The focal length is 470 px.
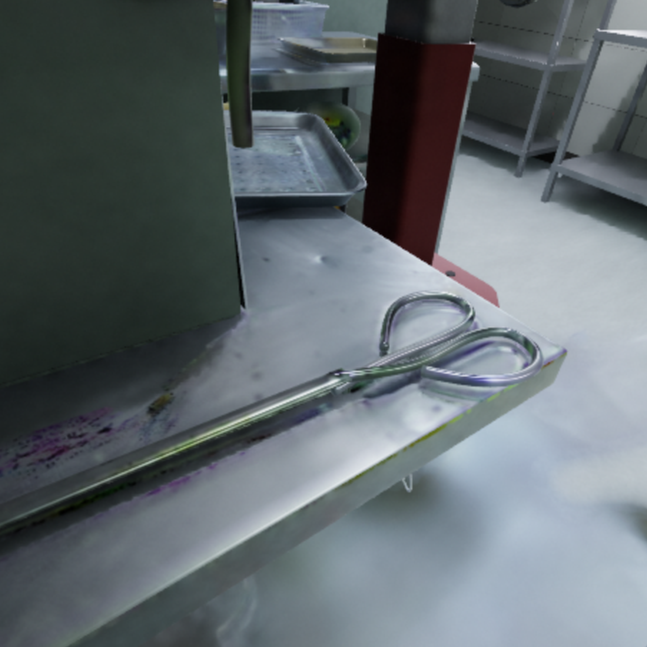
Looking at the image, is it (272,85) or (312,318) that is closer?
(312,318)

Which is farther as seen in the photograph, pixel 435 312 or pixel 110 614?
pixel 435 312

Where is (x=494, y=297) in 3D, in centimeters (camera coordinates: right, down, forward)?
(44.9, -6.6, 120.4)

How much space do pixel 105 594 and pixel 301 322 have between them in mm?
191

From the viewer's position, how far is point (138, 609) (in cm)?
17.3

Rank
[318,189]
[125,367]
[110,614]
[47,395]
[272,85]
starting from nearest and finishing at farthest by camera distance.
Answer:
[110,614] < [47,395] < [125,367] < [318,189] < [272,85]

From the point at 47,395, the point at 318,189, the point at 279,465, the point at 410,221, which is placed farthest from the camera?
the point at 410,221

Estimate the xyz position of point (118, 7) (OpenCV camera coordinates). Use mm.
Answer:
(-81, -125, 209)

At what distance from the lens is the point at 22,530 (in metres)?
0.197

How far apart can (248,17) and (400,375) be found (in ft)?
0.636

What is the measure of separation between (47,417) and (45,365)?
0.104 ft

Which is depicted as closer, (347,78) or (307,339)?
(307,339)

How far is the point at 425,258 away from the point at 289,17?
2.812 feet

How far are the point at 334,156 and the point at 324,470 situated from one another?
0.438 m

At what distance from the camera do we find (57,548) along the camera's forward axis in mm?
190

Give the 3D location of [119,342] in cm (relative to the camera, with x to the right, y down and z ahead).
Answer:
(-11.6, 1.2, 28.2)

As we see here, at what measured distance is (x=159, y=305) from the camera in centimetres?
28.4

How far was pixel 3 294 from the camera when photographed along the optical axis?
0.238 metres

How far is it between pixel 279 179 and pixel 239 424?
0.364 m

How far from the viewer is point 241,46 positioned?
236mm

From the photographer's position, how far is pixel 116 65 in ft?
0.715

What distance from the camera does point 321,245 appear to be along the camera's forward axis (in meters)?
0.416

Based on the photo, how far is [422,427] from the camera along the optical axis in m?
0.247
